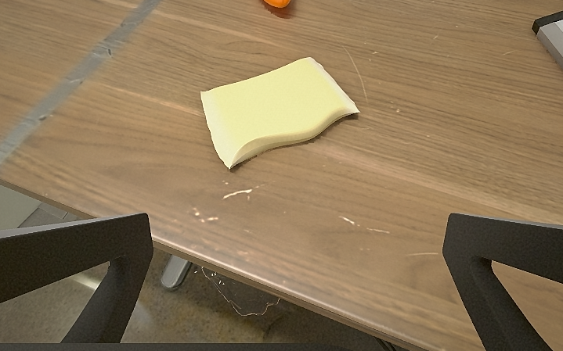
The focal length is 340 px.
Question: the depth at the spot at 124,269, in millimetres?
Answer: ~88 mm.

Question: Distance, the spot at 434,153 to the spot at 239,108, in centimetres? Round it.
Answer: ~16 cm.

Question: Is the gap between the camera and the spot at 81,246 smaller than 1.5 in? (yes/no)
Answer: No.

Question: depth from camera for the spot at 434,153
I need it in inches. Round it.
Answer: ~10 in.

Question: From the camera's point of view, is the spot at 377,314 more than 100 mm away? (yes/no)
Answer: Yes.

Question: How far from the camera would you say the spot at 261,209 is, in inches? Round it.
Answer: ~10 in.

